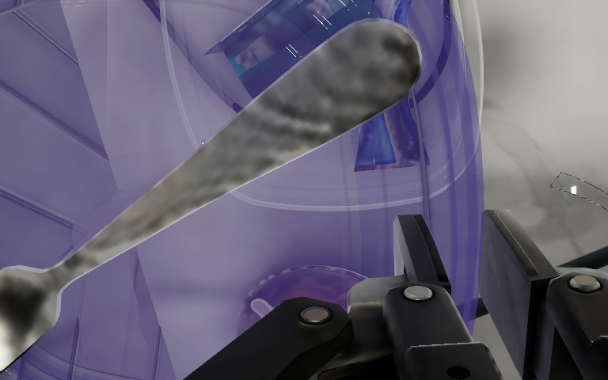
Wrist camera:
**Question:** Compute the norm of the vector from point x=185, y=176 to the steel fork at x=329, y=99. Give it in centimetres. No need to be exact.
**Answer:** 4 centimetres

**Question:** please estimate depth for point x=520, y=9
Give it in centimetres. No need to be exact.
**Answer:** 39 centimetres

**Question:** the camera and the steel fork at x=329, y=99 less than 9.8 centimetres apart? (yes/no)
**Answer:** no

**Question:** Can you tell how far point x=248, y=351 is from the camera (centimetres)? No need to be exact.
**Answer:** 11 centimetres

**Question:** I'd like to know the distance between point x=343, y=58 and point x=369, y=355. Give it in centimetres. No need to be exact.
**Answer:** 6 centimetres

